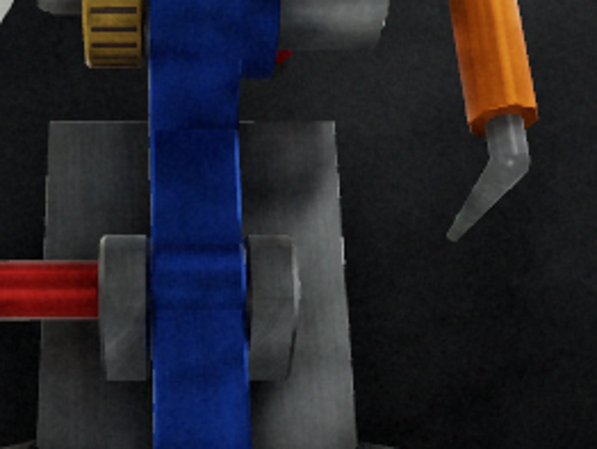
Query: How much distance lies between the pin seen at x=67, y=301 and the rocker seen at x=203, y=283, point to point? Use a full sentence.
Result: From the pin seen at x=67, y=301 to the rocker seen at x=203, y=283 it is 27 millimetres.
Query: At what distance from the camera does the rocker seen at x=203, y=283 appear? Use a full sentence.
Result: The rocker seen at x=203, y=283 appears at a camera distance of 203 millimetres.
Query: how far is the scriber seen at x=491, y=94 from the spot at pixel x=260, y=420 in real life
Reply in plain English.
Result: Straight-line distance, the spot at pixel x=260, y=420 to the scriber seen at x=491, y=94: 91 millimetres.
Query: Tell me the distance between the camera and the spot at pixel x=372, y=206. Use a full sentence.
Result: Along the camera's viewing axis, the spot at pixel x=372, y=206 is 271 millimetres out.
Query: Compute the norm of the vector from the spot at pixel x=520, y=62 to the spot at pixel x=242, y=153. Use a full sentence.
Result: The spot at pixel x=520, y=62 and the spot at pixel x=242, y=153 are 96 millimetres apart.
Query: i need the depth for the pin seen at x=67, y=301
Use a full sentence.
Result: The pin seen at x=67, y=301 is at a depth of 204 millimetres.
